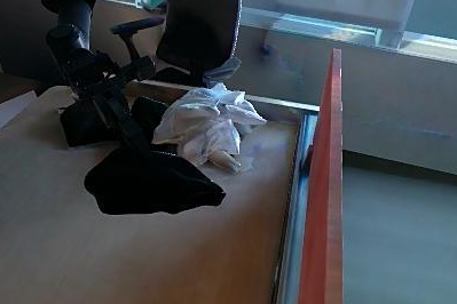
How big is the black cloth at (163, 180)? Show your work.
Actual size: about 24.3 cm
Endpoints: (83, 180), (213, 180)
Size in the image = 213 - 83 = 130 px
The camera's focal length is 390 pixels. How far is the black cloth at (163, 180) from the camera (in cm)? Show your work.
Distance from the camera = focal length * actual size / size in the image = 390 * 24.3 / 130 = 72.9 cm
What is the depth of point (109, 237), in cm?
95.2
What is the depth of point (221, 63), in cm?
182.7
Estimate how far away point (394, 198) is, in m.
2.191
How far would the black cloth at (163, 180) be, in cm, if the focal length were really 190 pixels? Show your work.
Distance from the camera = focal length * actual size / size in the image = 190 * 24.3 / 130 = 35.5 cm
